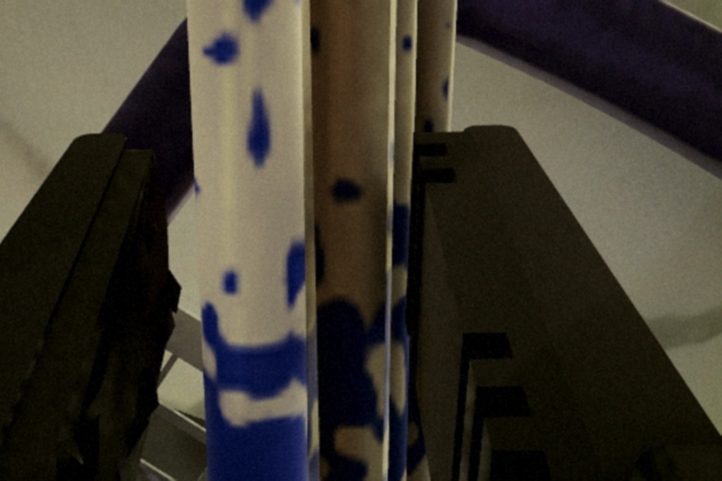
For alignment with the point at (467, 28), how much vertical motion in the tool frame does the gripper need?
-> up by 0.1 centimeters
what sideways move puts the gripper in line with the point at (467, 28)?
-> right by 2.0 centimeters
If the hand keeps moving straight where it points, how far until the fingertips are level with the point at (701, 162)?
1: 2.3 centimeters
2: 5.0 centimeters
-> 2
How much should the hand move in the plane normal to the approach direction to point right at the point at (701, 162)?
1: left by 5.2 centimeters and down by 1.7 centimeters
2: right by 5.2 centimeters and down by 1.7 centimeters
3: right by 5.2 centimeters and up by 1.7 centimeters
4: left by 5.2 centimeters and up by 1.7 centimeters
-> 2
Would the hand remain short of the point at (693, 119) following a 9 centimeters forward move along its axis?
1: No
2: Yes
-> 1
